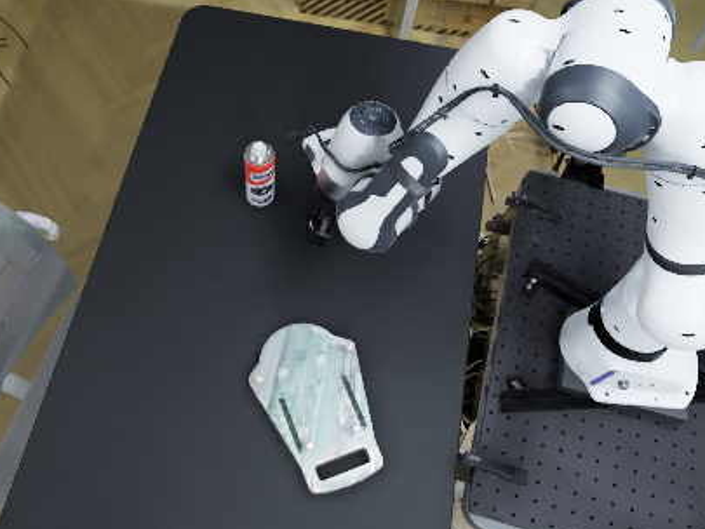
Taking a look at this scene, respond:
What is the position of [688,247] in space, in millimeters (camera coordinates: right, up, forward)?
(388, 20, 924)

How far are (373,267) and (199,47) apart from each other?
616 mm

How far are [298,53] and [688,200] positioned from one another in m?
0.971

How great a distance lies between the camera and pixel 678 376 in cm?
123.8

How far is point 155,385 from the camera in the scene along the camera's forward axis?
1290mm

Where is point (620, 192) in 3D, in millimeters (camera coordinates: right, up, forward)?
(518, 141, 1535)

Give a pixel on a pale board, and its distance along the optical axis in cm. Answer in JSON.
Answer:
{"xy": [308, 409], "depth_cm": 127.7}

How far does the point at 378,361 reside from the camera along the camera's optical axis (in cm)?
134.7

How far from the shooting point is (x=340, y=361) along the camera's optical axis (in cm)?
131.9

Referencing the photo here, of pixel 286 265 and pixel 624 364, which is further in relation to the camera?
pixel 286 265

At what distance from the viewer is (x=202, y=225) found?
142.9 centimetres

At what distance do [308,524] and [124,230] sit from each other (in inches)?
24.15

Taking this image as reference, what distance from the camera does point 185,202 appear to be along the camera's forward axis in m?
1.446

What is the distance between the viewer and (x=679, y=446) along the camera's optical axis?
131.6cm

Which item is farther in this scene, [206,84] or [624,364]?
[206,84]

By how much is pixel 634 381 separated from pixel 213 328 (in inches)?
27.30

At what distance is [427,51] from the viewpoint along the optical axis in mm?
1663
